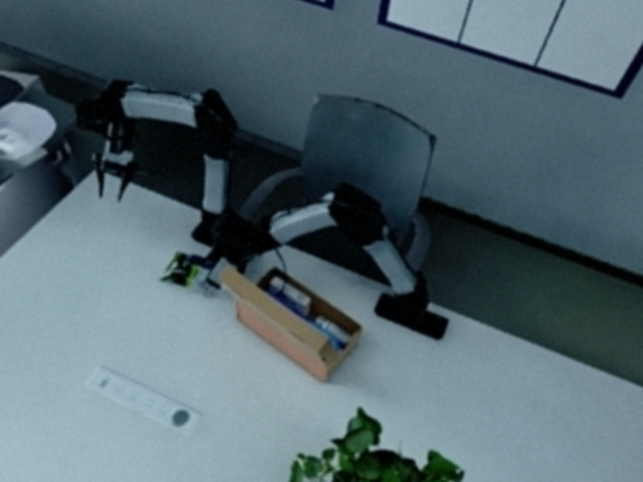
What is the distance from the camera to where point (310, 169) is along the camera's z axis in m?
2.034

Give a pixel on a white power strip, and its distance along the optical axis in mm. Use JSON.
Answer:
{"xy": [166, 410], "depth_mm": 1208}

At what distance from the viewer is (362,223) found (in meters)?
1.148

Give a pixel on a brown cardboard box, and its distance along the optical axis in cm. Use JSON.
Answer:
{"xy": [277, 315], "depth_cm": 113.3}

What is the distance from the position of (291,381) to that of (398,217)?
3.064 ft

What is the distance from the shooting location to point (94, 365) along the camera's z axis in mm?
1274

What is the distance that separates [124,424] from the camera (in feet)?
3.874

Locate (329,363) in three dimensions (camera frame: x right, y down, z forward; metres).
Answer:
(0.017, 0.292, 1.212)

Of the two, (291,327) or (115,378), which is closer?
(291,327)

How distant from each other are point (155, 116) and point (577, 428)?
1260 millimetres

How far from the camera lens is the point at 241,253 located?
1.335m

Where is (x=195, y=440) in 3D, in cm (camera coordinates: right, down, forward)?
(-29.3, 46.2, 116.8)

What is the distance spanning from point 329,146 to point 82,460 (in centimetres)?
130.3

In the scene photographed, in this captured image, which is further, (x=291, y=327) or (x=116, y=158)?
(x=116, y=158)

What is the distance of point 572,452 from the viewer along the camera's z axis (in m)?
1.221

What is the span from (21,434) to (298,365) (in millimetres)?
655

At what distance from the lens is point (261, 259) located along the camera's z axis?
1539 millimetres

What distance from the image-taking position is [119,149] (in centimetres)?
129.5

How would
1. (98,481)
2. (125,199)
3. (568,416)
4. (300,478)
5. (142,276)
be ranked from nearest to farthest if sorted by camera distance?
(300,478)
(98,481)
(568,416)
(142,276)
(125,199)
